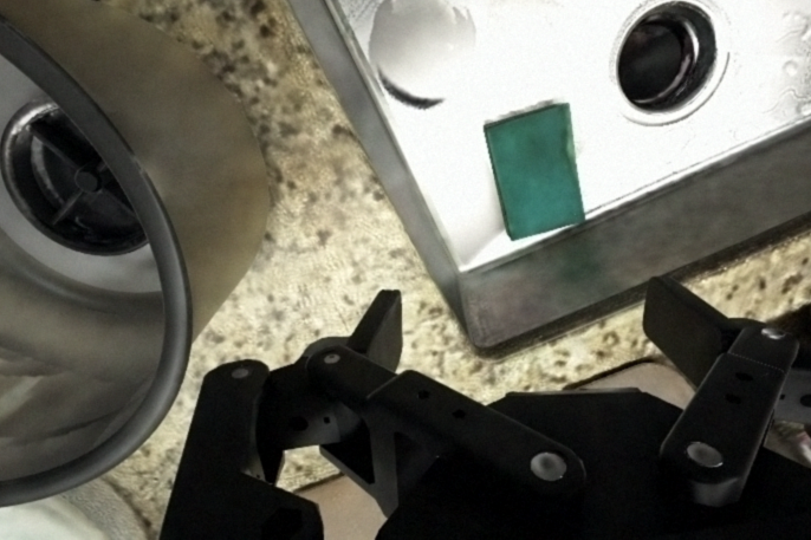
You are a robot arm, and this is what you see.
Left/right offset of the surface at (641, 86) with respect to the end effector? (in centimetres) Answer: right by 18.8 cm
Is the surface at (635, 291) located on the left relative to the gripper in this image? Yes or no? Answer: no
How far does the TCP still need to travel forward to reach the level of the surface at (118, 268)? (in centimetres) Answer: 11.3 cm
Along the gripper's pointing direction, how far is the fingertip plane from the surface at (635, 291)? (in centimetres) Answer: 13.9 cm
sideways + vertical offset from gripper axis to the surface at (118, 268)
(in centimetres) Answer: left by 22.3 cm / down by 3.7 cm
